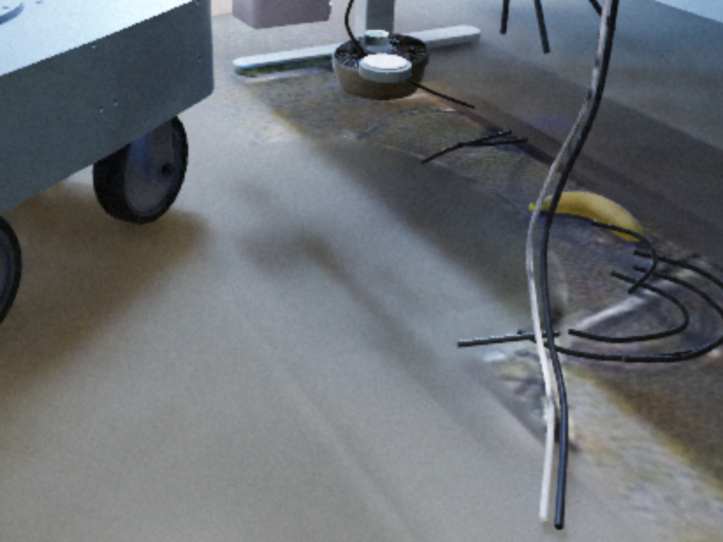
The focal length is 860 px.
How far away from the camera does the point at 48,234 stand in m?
1.267

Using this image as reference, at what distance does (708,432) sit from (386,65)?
540 mm

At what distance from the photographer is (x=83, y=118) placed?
3.119 ft

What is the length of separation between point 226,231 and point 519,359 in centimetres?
49.1

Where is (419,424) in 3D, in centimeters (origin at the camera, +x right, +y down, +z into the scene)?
(6.3, 16.9, 96.0)

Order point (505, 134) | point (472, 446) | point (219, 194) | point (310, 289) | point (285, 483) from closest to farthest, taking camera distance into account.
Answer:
point (285, 483)
point (472, 446)
point (310, 289)
point (219, 194)
point (505, 134)

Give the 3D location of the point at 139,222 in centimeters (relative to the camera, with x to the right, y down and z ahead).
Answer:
(-32.2, -7.0, 124.1)

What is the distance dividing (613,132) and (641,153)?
101 mm

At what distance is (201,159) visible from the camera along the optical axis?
1.513 m

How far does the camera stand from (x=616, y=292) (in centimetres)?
120.7

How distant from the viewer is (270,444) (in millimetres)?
922

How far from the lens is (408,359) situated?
105.7 cm

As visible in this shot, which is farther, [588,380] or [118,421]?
[588,380]

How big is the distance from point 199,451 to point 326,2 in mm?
605

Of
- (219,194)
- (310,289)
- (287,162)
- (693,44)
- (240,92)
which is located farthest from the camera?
(693,44)

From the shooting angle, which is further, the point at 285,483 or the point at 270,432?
the point at 270,432

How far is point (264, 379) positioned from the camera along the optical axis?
1012 mm

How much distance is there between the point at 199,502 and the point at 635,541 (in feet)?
1.376

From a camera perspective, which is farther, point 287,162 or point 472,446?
point 287,162

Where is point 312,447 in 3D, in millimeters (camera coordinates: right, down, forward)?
(-53, 187, 921)

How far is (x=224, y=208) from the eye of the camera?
1362 millimetres

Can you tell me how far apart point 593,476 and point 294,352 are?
0.371 m

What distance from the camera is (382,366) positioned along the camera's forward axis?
41.05 inches
